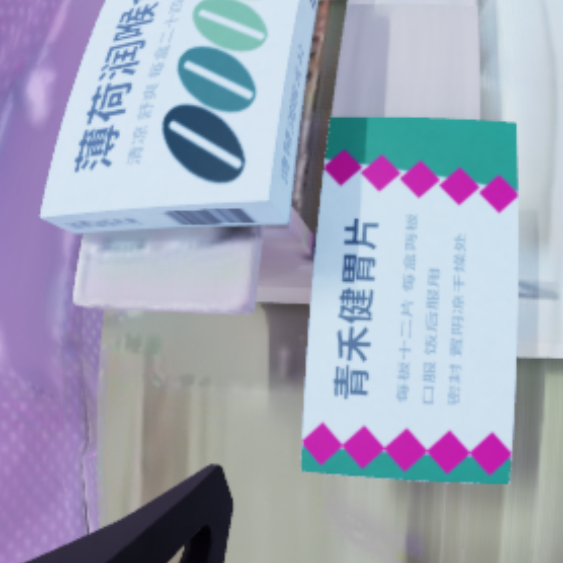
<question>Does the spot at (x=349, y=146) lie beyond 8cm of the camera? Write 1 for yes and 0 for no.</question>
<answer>1</answer>
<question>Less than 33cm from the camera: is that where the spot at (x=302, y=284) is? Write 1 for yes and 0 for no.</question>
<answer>1</answer>
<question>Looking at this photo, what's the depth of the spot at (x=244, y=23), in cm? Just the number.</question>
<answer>14.1</answer>
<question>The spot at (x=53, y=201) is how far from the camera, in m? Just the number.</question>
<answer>0.147</answer>
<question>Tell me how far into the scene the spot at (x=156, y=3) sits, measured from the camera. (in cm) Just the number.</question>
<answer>15.5</answer>
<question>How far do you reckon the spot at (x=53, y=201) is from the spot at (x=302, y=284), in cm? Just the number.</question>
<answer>12.8</answer>
